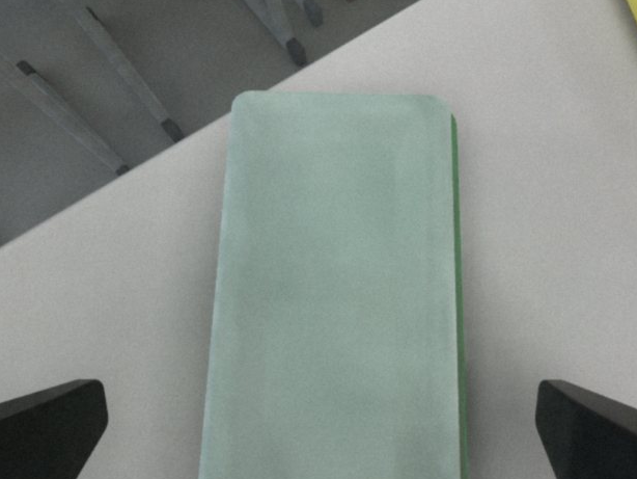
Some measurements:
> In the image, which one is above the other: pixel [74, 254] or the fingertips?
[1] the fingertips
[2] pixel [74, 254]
2
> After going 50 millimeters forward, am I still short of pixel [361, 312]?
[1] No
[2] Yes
1
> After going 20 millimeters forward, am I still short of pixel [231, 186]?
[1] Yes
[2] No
1
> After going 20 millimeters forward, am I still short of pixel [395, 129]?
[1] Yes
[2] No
1
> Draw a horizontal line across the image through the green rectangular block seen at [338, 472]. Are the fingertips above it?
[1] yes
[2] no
1
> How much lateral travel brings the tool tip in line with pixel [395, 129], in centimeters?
Right: 1.7 centimeters
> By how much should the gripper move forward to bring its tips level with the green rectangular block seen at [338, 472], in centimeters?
0.8 centimeters
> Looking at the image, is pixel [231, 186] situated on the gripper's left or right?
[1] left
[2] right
1
